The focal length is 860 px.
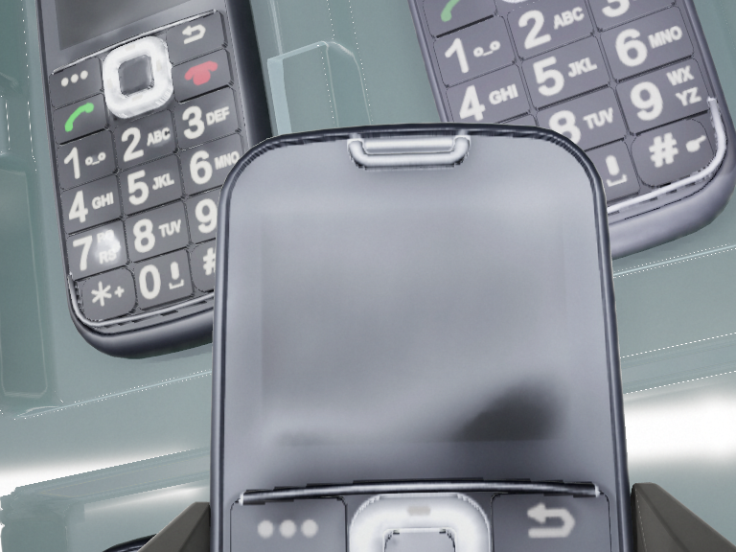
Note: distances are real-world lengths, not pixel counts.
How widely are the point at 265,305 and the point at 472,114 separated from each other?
0.08 meters

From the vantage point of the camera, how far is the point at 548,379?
10.9cm

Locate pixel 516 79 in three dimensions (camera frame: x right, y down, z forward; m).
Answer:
(0.029, -0.039, 0.169)

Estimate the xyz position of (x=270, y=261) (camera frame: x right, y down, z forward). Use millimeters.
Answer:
(-13, -2, 113)

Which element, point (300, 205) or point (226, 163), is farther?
point (226, 163)

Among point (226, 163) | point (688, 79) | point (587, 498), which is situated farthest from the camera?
point (226, 163)

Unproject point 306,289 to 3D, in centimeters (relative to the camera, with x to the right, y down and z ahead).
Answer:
(-0.8, 0.2, 11.2)

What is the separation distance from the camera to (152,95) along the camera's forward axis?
197 mm

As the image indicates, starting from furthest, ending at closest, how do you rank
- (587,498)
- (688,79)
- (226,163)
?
(226,163), (688,79), (587,498)

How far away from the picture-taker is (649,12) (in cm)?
16.2

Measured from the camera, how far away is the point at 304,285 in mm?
112

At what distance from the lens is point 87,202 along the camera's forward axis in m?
0.20

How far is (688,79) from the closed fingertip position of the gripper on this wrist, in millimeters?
98

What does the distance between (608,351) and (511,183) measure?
25mm

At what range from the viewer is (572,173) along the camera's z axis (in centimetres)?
11.2

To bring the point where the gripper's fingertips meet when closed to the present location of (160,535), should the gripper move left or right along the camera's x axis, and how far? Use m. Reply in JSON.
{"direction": "left", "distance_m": 0.031}

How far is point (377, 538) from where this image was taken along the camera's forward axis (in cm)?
10.6

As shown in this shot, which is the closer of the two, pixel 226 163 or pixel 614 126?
pixel 614 126

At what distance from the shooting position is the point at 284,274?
0.11 m

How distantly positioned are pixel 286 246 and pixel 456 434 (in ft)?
0.11

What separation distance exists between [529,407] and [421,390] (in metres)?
0.01

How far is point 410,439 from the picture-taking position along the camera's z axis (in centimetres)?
10.9

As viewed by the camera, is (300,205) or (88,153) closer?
(300,205)

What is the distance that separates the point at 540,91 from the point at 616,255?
0.116ft

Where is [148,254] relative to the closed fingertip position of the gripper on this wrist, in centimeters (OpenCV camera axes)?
(-5.6, -3.8, 7.8)

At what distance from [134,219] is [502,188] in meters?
0.11
